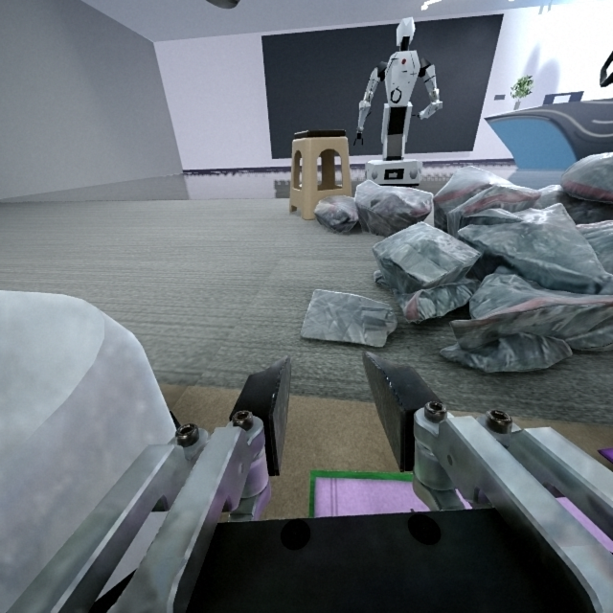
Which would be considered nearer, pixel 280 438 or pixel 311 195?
pixel 280 438

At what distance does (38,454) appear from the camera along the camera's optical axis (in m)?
0.129

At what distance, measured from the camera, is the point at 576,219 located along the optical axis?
0.809 m

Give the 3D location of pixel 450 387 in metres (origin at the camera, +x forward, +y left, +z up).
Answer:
(0.484, -0.254, -0.143)

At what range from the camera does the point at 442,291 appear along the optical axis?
0.595 m

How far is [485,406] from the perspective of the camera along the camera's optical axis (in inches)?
17.56

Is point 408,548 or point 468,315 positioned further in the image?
point 468,315

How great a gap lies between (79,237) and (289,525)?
2018 millimetres

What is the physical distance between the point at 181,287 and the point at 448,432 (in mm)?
952

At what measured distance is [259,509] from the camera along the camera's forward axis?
7.0 cm

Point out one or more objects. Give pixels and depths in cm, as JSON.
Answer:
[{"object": "plastic bag", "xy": [345, 208], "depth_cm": 134.9}]

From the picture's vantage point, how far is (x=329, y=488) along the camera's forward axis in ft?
0.797

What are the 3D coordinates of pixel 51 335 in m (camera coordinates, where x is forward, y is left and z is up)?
(0.181, 0.168, -0.019)

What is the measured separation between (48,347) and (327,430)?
337 millimetres

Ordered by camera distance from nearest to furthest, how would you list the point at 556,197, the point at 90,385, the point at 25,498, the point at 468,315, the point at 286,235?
the point at 25,498 → the point at 90,385 → the point at 468,315 → the point at 556,197 → the point at 286,235

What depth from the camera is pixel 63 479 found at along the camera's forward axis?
0.135 meters

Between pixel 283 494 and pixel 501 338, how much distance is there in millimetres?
451

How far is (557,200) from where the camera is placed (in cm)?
86.7
